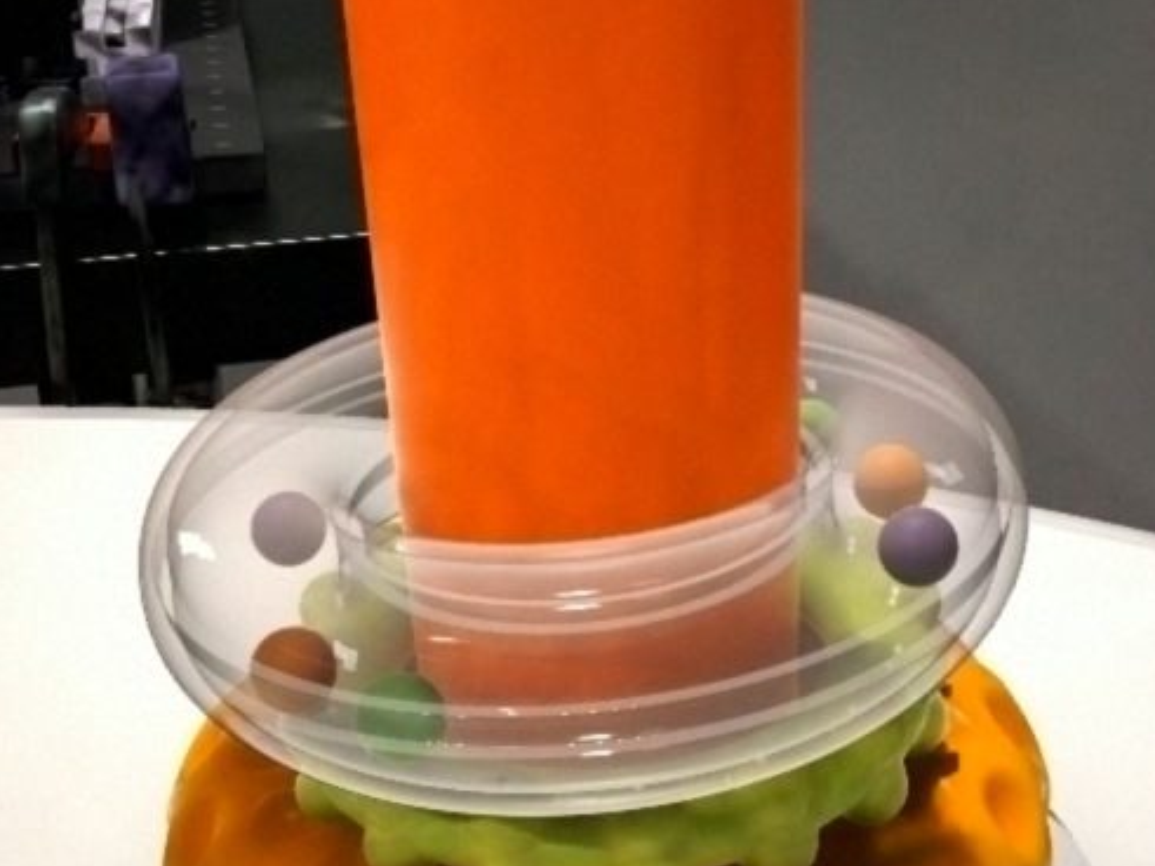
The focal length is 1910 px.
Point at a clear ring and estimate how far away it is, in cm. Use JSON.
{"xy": [297, 528], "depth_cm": 15.9}
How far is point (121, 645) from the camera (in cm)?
30.1
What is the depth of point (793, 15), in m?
0.157
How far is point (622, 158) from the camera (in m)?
0.149
